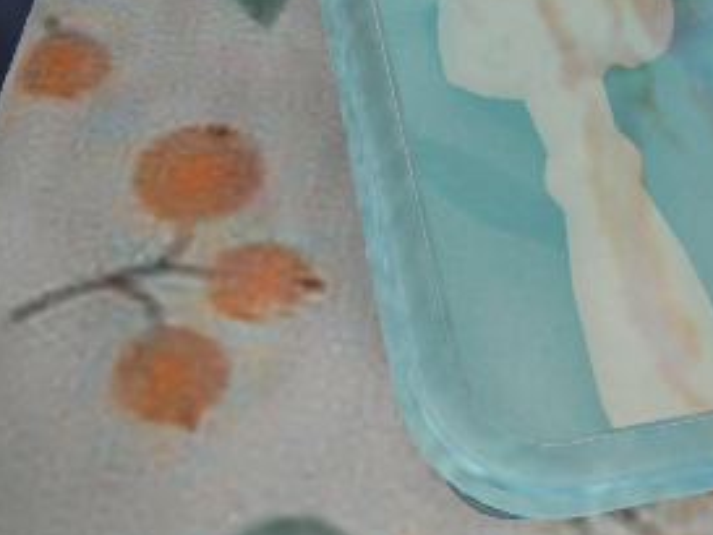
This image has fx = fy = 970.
camera depth of point 152,163 - 22.2 cm
point 9,150 depth - 22.4 cm
point 173,390 camera distance - 19.5 cm
